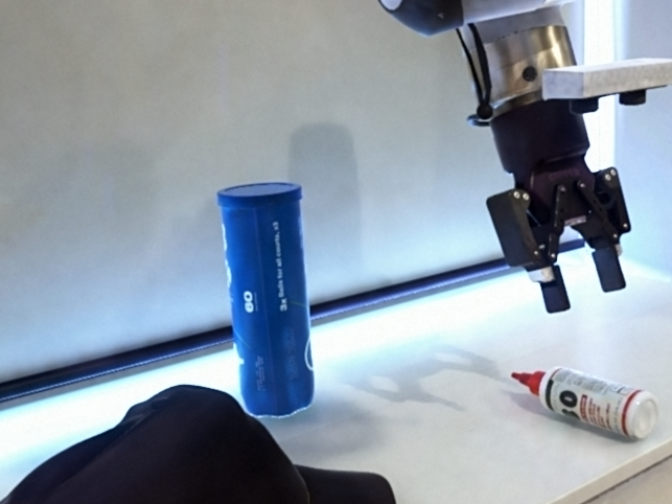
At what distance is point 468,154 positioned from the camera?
1108 millimetres

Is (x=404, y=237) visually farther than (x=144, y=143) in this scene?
Yes

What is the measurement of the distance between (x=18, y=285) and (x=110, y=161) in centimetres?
14.3

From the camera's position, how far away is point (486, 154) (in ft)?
3.691

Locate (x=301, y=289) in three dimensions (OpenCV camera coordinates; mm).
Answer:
(-31, 34, 805)

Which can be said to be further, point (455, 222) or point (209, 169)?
point (455, 222)

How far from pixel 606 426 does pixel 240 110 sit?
0.483 metres

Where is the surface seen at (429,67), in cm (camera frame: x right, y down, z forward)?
(11.3, -22.3, 104.4)

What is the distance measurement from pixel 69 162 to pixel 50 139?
27 millimetres

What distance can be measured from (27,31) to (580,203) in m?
0.504

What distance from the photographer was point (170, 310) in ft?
2.971

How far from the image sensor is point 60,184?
82.2cm

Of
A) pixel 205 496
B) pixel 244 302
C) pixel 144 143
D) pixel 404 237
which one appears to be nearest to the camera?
pixel 205 496

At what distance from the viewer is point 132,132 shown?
2.796ft

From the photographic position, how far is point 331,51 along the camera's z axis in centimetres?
96.1

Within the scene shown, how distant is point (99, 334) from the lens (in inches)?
34.09

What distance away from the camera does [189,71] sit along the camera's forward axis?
87.4 centimetres
